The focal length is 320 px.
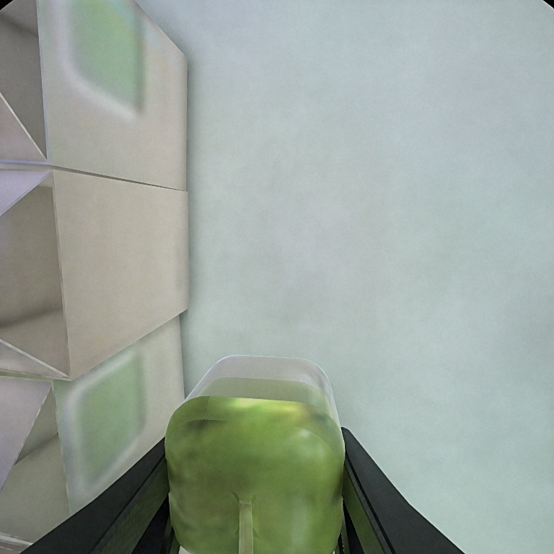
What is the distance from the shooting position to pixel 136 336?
10.4 cm

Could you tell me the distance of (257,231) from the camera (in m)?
0.130

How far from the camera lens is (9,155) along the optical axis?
6.9 cm

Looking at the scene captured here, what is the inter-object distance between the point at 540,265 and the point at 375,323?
0.199 feet

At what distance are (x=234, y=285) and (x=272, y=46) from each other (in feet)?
0.298

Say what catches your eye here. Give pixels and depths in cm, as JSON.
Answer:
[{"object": "green case", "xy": [229, 446], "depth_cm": 7.3}]

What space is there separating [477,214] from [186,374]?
0.136 meters

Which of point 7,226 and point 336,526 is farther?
point 7,226

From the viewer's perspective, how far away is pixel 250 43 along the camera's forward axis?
0.118 meters

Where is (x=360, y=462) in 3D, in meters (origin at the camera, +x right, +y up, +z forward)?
(0.021, -0.046, 0.079)

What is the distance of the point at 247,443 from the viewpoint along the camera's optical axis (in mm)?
73

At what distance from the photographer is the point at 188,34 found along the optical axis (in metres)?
0.121

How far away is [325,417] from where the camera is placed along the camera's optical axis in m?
0.078

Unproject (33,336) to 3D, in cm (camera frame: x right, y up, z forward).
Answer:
(-7.8, -1.9, 10.2)

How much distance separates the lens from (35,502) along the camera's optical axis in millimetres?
105

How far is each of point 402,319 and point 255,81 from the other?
10.7cm

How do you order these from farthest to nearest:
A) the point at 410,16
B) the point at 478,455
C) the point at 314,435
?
the point at 478,455, the point at 410,16, the point at 314,435

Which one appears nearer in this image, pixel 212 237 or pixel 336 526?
pixel 336 526
